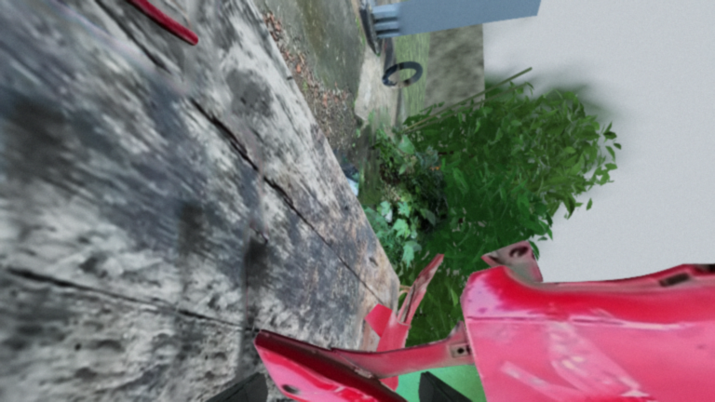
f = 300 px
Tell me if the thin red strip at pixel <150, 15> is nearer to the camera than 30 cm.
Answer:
yes
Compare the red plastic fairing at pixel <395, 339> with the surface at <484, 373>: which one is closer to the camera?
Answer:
the surface at <484, 373>
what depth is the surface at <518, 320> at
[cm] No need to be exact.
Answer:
roughly 23 cm
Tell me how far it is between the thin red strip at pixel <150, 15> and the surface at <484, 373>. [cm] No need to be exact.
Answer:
roughly 36 cm
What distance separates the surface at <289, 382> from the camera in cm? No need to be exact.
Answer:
roughly 29 cm
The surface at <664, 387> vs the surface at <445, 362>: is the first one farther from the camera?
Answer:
no
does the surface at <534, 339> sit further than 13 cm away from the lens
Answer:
yes
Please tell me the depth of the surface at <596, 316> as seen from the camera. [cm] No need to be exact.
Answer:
roughly 20 cm
